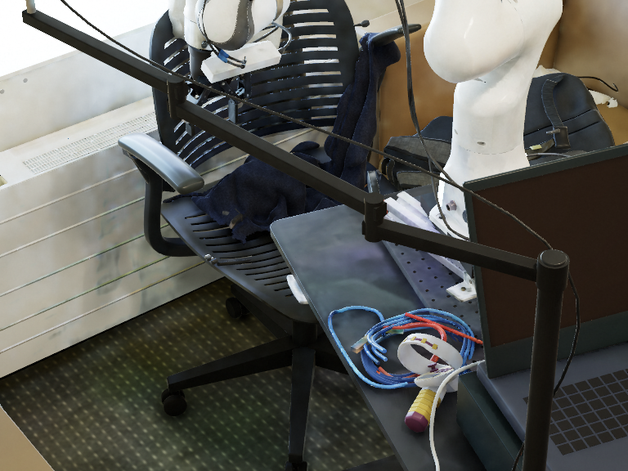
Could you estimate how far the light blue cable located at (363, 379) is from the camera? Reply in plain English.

The depth of the light blue cable located at (363, 379) is 2.14m.

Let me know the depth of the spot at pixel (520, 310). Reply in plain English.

The depth of the spot at pixel (520, 310) is 1.94m.

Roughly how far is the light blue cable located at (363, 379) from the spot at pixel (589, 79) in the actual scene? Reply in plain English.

Taking depth into account, the light blue cable located at (363, 379) and the spot at pixel (589, 79) are 1.41m apart.

